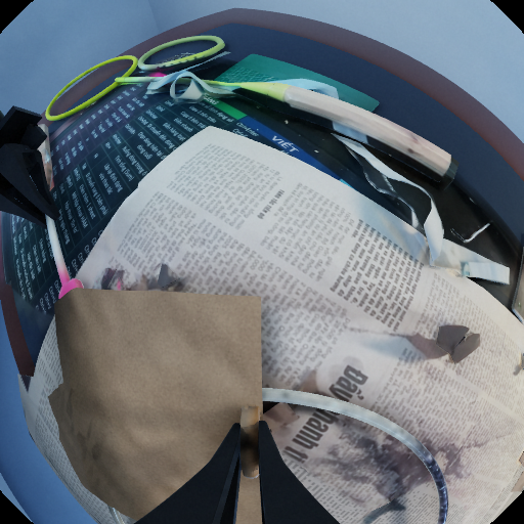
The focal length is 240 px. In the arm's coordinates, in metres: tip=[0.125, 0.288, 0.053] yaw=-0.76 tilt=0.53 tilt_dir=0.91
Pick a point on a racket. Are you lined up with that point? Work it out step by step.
Racket: at (215, 48)
Spot straight below the gripper: (252, 420)
Gap right in the image: about -0.067 m
Gap up in the image: about 0.439 m
Image right, in the arm's axes = (cos(yaw), sin(yaw)) = (cos(-0.76), sin(-0.76)) = (0.725, -0.689)
Image up, in the arm's axes = (-sin(yaw), cos(yaw)) = (0.689, 0.725)
Move = gap right * image right + gap up * image up = -0.067 * (0.725, -0.689) + 0.439 * (0.689, 0.725) = (0.254, 0.364) m
Goal = tip + move = (0.125, 0.288) + (0.254, 0.364) = (0.379, 0.652) m
Distance to move = sqrt(0.254^2 + 0.364^2) = 0.444 m
Lined up (within 0.02 m)? 0.444 >= 0.02, so no
